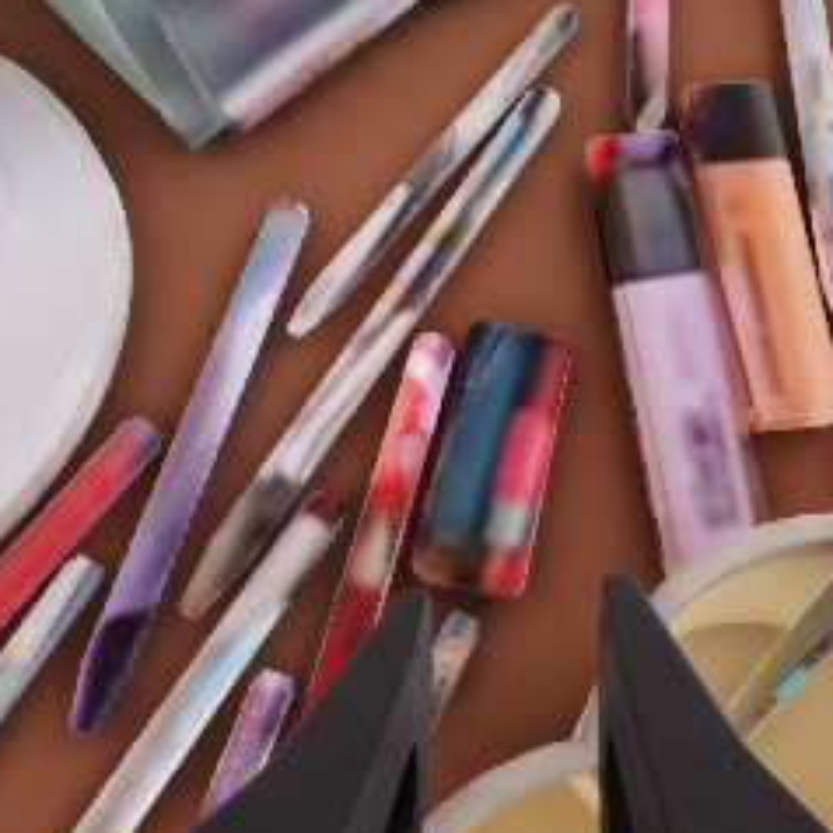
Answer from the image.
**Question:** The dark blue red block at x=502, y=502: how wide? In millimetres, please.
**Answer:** 24

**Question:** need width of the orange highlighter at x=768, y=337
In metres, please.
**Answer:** 0.025

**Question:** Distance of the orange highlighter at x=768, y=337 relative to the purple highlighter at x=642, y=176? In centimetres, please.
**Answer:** 5.3

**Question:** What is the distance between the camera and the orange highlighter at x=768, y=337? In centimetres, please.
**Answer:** 24.9

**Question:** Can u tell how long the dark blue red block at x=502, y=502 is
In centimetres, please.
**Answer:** 6.3

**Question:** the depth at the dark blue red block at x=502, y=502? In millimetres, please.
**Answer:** 231

